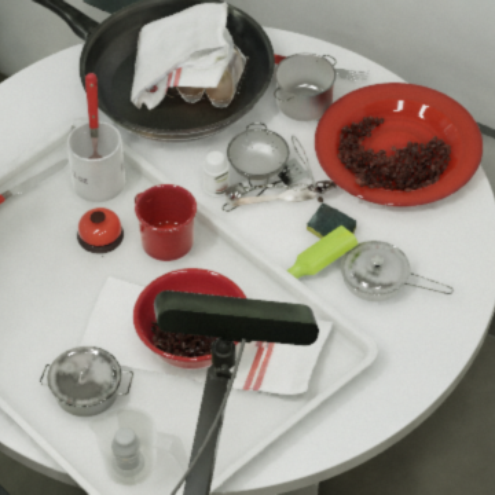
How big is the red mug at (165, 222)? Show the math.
Actual size: about 11.3 cm
Opposite edges: (165, 184), (165, 260)
Size in the image = 260 - 184 = 76 px
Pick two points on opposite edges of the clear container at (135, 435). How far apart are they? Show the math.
Actual size: about 9.9 cm
Opposite edges: (124, 407), (151, 475)
Size in the image = sqrt((151 - 124)^2 + (475 - 407)^2) = 73 px
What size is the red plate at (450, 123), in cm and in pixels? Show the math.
Actual size: about 25.6 cm
Opposite edges: (314, 144), (482, 144)
Size in the image = 482 - 314 = 168 px
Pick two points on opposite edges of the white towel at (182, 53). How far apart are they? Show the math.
Actual size: about 16.9 cm
Opposite edges: (134, 71), (230, 37)
Size in the image = sqrt((230 - 134)^2 + (71 - 37)^2) = 102 px
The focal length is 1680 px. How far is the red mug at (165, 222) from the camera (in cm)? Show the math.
Distance = focal length * actual size / size in the image = 1680 * 11.3 / 76 = 249.8 cm
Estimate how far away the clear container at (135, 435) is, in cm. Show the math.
Distance = focal length * actual size / size in the image = 1680 * 9.9 / 73 = 227.8 cm
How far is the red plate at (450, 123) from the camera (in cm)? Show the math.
Distance = focal length * actual size / size in the image = 1680 * 25.6 / 168 = 256.0 cm
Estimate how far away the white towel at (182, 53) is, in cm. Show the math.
Distance = focal length * actual size / size in the image = 1680 * 16.9 / 102 = 278.4 cm
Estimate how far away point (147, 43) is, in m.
2.722
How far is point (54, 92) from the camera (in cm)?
272.5
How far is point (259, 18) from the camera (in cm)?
300.8
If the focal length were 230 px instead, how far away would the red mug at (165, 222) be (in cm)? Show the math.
Distance = focal length * actual size / size in the image = 230 * 11.3 / 76 = 34.2 cm
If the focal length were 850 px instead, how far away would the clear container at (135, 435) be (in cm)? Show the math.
Distance = focal length * actual size / size in the image = 850 * 9.9 / 73 = 115.3 cm
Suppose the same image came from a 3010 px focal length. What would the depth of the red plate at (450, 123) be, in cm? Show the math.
Distance = focal length * actual size / size in the image = 3010 * 25.6 / 168 = 458.7 cm
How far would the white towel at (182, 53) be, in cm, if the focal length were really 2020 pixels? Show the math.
Distance = focal length * actual size / size in the image = 2020 * 16.9 / 102 = 334.7 cm
